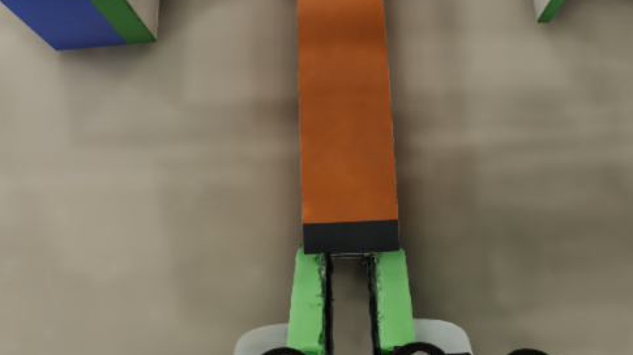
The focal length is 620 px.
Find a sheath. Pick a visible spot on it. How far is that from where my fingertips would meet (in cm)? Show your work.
Where the fingertips would meet: at (350, 283), depth ≈ 15.6 cm
Sheath: at (358, 189), depth ≈ 15.4 cm
Forward = object depth − fingertip depth = 15.4 − 15.6 = -0.2 cm
Right of the fingertips ≈ 0.2 cm
Down from the fingertips ≈ -2.5 cm
Distance = √(forward² + right² + down²) = √((-0.2)² + 0.2² + (-2.5)²) = 2.5 cm
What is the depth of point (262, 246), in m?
0.17
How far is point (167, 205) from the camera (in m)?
0.18
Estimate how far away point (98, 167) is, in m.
0.18
